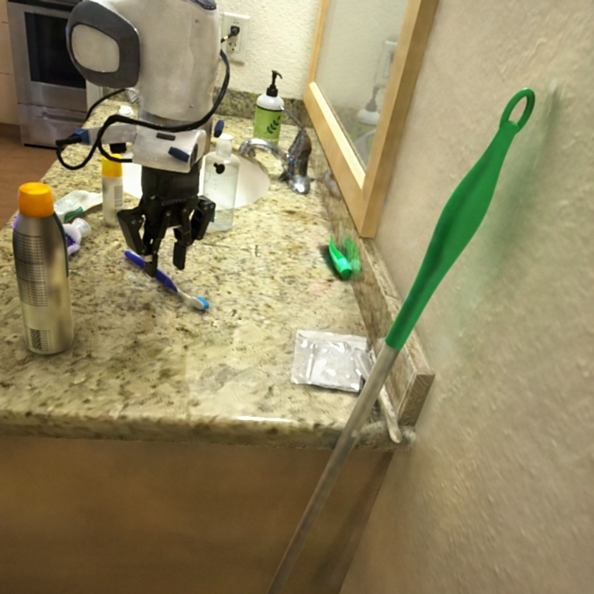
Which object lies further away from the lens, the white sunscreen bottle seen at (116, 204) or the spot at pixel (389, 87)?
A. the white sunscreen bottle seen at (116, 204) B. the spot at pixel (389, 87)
A
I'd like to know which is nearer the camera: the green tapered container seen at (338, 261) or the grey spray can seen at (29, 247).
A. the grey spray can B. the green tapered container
A
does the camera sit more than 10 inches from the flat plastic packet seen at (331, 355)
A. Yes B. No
A
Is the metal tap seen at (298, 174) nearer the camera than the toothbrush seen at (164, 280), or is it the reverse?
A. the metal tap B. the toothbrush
B
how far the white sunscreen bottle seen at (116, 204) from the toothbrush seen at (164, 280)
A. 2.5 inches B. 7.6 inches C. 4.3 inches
B
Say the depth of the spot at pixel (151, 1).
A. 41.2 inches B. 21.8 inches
B
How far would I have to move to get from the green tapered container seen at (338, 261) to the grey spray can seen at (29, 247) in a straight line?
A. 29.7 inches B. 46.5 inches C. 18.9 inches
C
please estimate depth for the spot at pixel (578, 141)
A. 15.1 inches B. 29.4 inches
A
